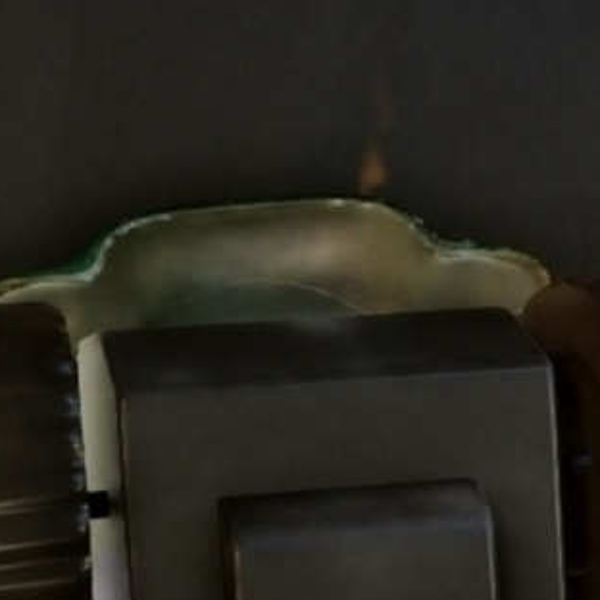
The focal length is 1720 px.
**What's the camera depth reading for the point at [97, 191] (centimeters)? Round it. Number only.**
16

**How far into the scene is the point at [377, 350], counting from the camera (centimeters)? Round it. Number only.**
12

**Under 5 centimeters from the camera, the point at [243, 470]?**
No

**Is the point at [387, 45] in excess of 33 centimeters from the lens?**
No

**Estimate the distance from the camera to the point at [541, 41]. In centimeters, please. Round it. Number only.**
17

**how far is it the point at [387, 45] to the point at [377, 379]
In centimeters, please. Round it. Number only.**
6

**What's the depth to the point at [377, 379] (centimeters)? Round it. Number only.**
12

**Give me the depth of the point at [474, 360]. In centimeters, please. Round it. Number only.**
12

